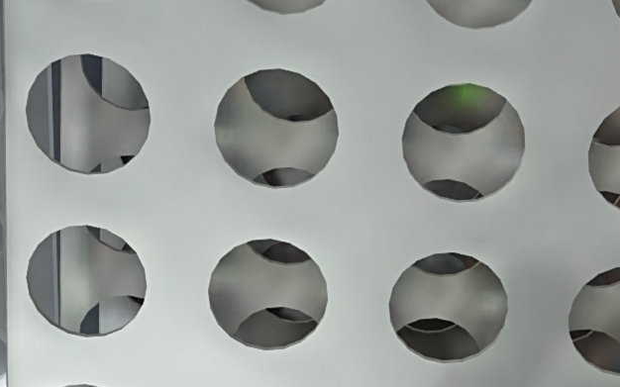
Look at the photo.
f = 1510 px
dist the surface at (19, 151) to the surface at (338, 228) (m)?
0.034 m.
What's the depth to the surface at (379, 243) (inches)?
6.3 in.
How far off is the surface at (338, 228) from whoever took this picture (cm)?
15.9 cm.
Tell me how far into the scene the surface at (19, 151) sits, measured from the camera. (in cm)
15.9 cm.
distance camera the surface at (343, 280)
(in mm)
161 mm.
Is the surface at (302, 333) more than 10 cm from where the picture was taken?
Yes.
